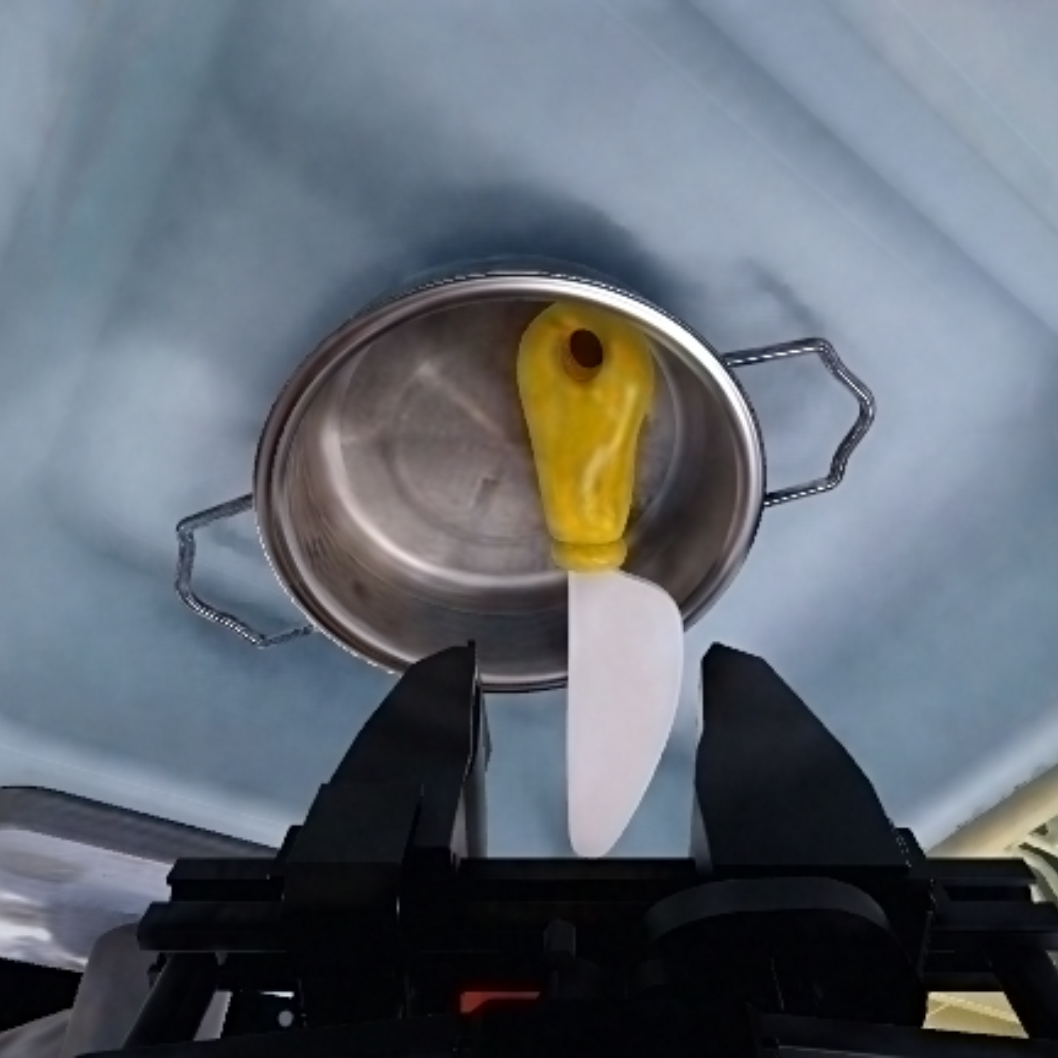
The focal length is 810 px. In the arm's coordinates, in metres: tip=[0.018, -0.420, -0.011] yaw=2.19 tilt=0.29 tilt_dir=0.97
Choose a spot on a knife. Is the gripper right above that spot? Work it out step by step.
Knife: pixel (574, 429)
Where the gripper would land: (567, 534)
Error right in the picture ~ 0.001 m
Error up in the picture ~ 0.022 m
Picture right, in the arm's axes = (cos(yaw), sin(yaw)) = (cos(2.19), sin(2.19)) = (-0.580, 0.814)
Picture up, in the arm's axes = (-sin(yaw), cos(yaw)) = (-0.814, -0.580)
Move = error right * picture right + error up * picture up = 0.001 * (-0.580, 0.814) + 0.022 * (-0.814, -0.580) = (-0.018, -0.012) m
New position = tip + move = (0.018, -0.420) + (-0.018, -0.012) = (0.000, -0.432) m
Length of the move = sqrt((-0.018)**2 + (-0.012)**2) = 0.022 m
Lined up (within 0.02 m)? 0.022 >= 0.02, so no
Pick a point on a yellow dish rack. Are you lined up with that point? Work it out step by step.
Yellow dish rack: pixel (1007, 824)
Where the gripper would land: (567, 534)
Error right in the picture ~ 0.099 m
Error up in the picture ~ -0.064 m
Picture right, in the arm's axes = (cos(yaw), sin(yaw)) = (cos(2.19), sin(2.19)) = (-0.580, 0.814)
Picture up, in the arm's axes = (-sin(yaw), cos(yaw)) = (-0.814, -0.580)
Move = error right * picture right + error up * picture up = 0.099 * (-0.580, 0.814) + (-0.064) * (-0.814, -0.580) = (-0.005, 0.118) m
New position = tip + move = (0.018, -0.420) + (-0.005, 0.118) = (0.013, -0.302) m
Length of the move = sqrt((-0.005)**2 + 0.118**2) = 0.118 m
Lined up (within 0.02 m)? 0.118 >= 0.02, so no
